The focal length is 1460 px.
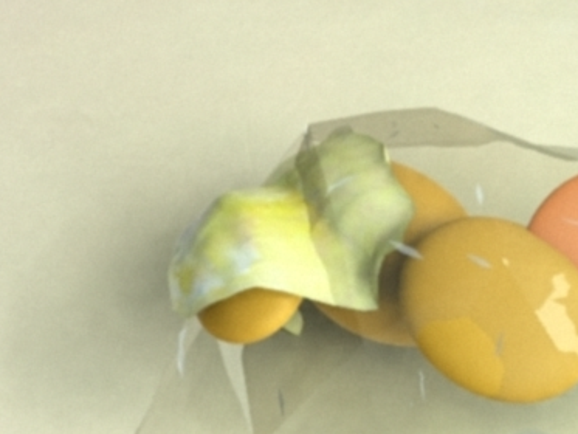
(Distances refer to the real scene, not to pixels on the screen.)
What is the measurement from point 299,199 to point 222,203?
2.3cm

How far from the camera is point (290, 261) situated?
415mm

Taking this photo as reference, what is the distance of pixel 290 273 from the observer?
0.413 meters

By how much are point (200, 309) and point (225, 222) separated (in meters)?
0.027

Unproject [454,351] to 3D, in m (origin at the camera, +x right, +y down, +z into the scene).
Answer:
(0.046, 0.037, 0.404)

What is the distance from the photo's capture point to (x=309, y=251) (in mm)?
418

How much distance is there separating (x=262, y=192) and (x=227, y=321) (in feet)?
0.138

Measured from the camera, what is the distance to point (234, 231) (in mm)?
420

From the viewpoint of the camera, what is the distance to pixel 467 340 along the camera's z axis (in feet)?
1.327

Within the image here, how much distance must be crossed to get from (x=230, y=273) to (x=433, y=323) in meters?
0.059

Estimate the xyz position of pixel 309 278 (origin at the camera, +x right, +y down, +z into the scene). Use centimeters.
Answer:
(0.6, 1.7, 41.4)

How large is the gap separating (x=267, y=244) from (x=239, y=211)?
0.047 ft

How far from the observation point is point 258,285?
0.409m

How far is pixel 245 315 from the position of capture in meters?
0.412

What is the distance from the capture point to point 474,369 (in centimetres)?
40.4

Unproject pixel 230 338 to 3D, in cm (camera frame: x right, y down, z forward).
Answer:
(-1.7, 3.5, 41.4)

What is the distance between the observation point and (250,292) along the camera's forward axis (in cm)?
41.4
